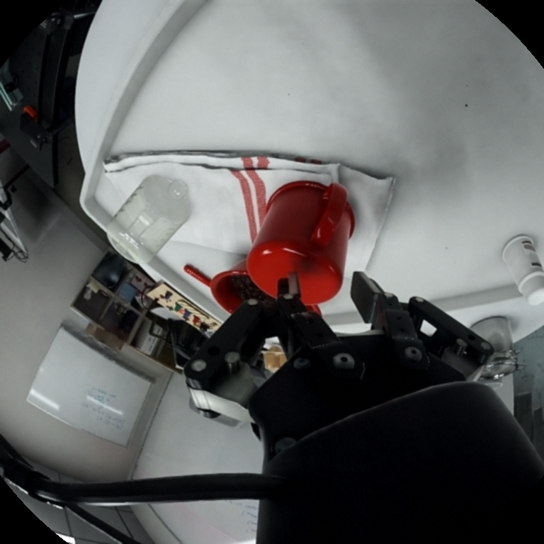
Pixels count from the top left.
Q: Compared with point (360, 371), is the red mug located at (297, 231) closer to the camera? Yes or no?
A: No
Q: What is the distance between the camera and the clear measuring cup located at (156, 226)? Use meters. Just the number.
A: 0.227
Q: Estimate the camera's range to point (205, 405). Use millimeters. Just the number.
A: 75
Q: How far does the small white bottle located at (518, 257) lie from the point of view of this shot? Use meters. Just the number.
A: 0.146
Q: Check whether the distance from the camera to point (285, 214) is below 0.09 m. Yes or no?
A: No
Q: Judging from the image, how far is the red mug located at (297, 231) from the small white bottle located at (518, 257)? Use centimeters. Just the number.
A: 24.1
